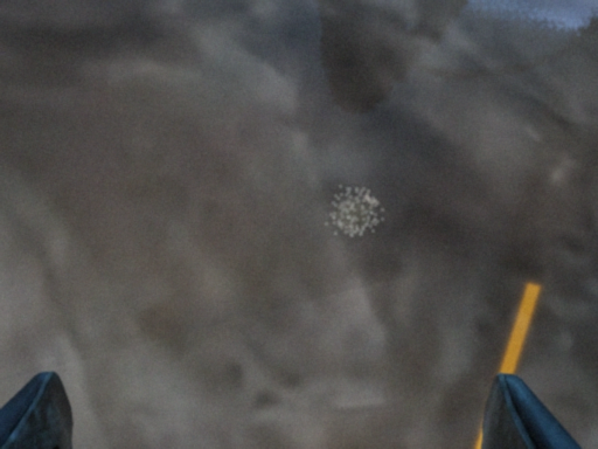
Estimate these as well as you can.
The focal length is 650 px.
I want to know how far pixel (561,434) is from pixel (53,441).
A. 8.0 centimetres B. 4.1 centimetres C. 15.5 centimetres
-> A.
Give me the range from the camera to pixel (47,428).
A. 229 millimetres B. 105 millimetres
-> B.
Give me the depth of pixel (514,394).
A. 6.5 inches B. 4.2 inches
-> B.
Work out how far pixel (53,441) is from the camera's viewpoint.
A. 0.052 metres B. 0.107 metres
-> B.
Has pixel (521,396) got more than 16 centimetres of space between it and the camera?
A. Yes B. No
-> B.
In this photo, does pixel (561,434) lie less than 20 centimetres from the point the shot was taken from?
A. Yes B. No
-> A.
